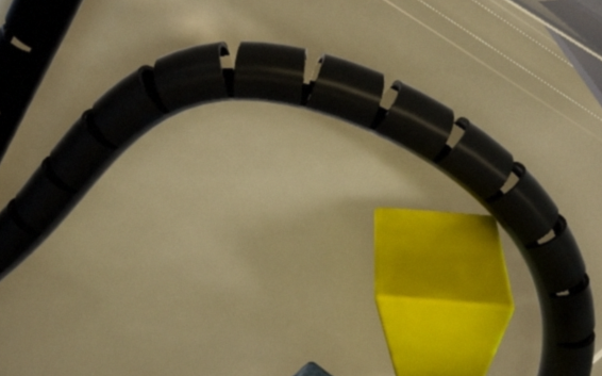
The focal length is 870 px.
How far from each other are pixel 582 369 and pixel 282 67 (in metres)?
0.091

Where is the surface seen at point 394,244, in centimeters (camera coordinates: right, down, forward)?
(1.8, 1.1, 16.5)

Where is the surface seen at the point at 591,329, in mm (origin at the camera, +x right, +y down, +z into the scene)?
(60, 29, 179)

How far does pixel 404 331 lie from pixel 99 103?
70 mm

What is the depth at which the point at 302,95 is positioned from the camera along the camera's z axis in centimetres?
16.2

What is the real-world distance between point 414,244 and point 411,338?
19mm

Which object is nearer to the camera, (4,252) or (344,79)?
(344,79)

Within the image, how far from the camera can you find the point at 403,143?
0.519ft

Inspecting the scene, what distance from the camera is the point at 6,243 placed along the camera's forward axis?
0.574ft

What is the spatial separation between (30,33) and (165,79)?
0.025 metres

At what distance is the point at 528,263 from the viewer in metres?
0.172

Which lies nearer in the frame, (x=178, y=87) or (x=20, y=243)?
(x=178, y=87)

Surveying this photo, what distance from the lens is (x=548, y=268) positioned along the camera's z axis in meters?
0.170

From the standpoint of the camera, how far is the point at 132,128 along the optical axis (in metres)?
0.159

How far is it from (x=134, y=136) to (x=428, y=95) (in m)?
0.055

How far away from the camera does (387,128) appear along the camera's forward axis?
156mm

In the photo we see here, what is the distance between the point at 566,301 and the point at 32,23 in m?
0.114

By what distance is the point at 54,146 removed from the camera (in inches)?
6.59

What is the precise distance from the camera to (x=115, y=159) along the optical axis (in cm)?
16.6

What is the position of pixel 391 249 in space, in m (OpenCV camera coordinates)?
(0.017, 0.012, 0.164)
